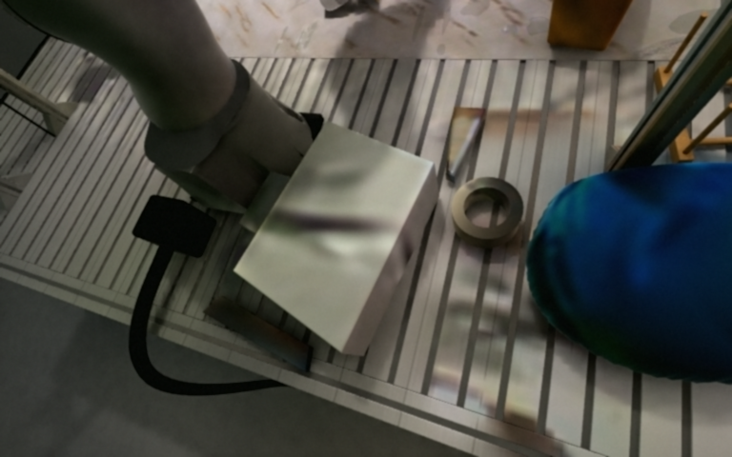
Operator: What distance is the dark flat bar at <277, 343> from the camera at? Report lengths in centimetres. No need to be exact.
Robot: 50
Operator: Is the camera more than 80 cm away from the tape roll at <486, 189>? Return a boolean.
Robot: False
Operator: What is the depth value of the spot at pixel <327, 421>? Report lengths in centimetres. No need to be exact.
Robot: 116
